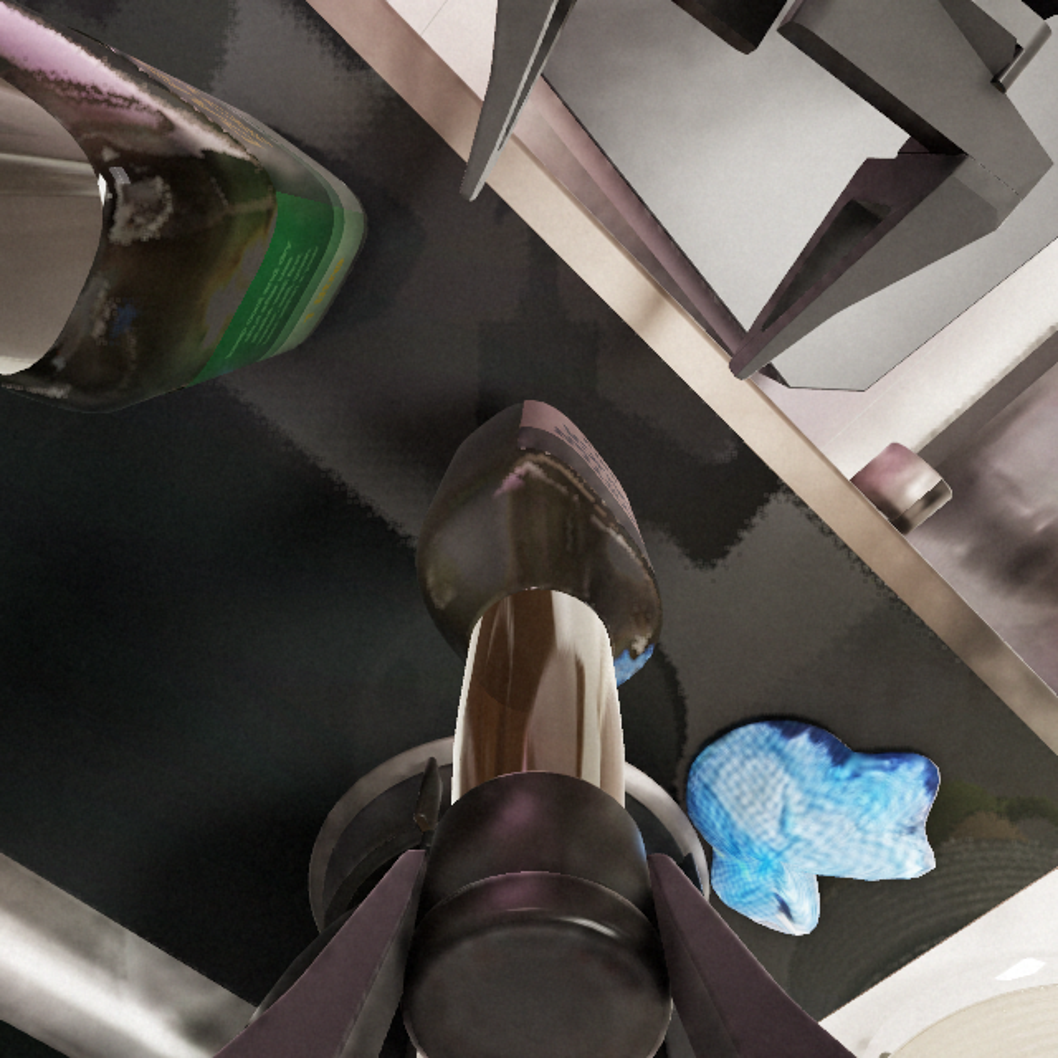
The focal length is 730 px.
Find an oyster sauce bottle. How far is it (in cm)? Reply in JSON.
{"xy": [559, 577], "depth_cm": 15.9}
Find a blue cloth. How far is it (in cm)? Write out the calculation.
Location: (759, 795)
Opposite edges: (691, 822), (925, 835)
Apparent span = √((925 - 691)² + (835 - 822)²) = 234 px
Real span ≈ 12.4 cm
Depth = focal length · real span / apparent span = 730 · 12.4 / 234 = 38.7 cm
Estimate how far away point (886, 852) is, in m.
0.38
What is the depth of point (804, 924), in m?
0.40
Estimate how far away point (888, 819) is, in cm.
37.4
